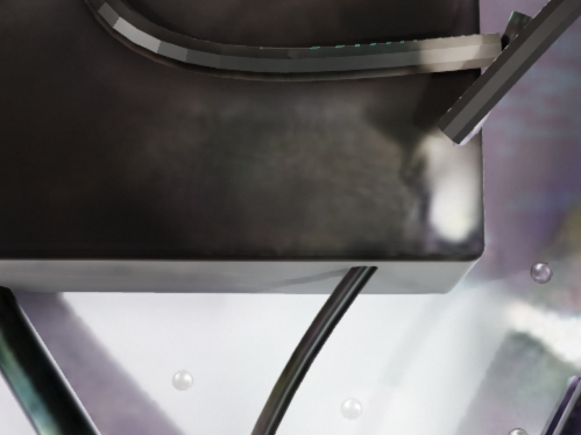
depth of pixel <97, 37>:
24.9cm
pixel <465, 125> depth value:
23.4cm
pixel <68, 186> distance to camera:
24.3cm
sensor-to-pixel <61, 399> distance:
26.5cm
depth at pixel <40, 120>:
24.6cm
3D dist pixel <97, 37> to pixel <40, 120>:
2.1cm
